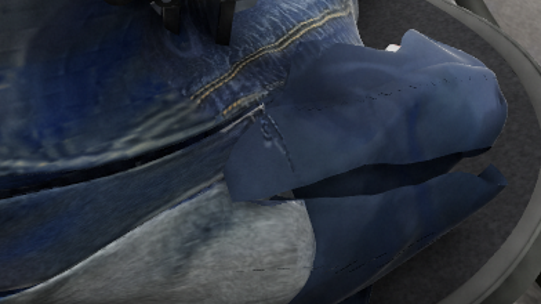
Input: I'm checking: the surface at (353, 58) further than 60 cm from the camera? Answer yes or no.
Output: No.
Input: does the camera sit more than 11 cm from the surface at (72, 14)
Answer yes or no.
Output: Yes.
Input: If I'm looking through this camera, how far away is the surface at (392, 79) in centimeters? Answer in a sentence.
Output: It's 31.6 cm away.
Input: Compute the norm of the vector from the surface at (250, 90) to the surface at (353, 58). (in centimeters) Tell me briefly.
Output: ~6.4 cm
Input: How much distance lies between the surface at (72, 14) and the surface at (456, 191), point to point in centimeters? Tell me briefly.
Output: 19.6 cm
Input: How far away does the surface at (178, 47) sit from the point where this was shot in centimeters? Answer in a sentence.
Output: Its depth is about 28.7 cm.
